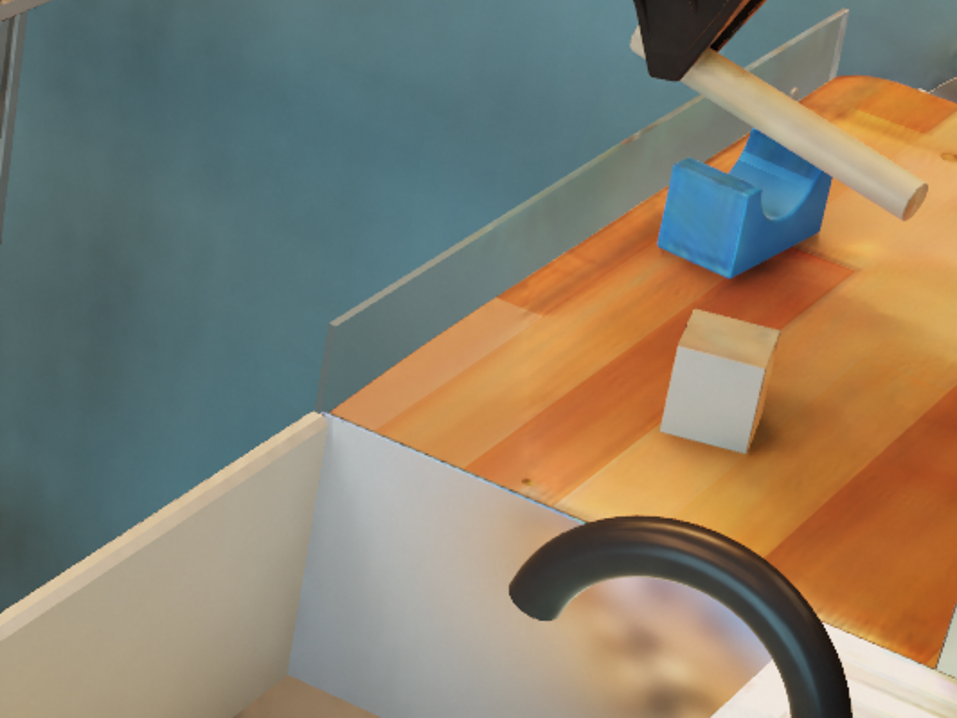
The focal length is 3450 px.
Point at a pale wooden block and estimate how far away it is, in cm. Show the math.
Location: (724, 409)
Endpoints: (704, 442), (735, 318)
Apparent span = sqrt((735 - 704)^2 + (442 - 318)^2) = 128 px
Real span ≈ 4.0 cm
Depth = focal length * real span / apparent span = 3450 * 4.0 / 128 = 107.8 cm
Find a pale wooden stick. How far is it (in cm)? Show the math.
Location: (790, 119)
Endpoints: (794, 152), (817, 115)
Apparent span = sqrt((817 - 794)^2 + (152 - 115)^2) = 44 px
Real span ≈ 1.5 cm
Depth = focal length * real span / apparent span = 3450 * 1.5 / 44 = 117.6 cm
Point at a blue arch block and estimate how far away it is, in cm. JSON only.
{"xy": [724, 216], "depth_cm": 115.1}
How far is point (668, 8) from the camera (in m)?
1.160
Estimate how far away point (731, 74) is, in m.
1.167
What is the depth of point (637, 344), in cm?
110.4
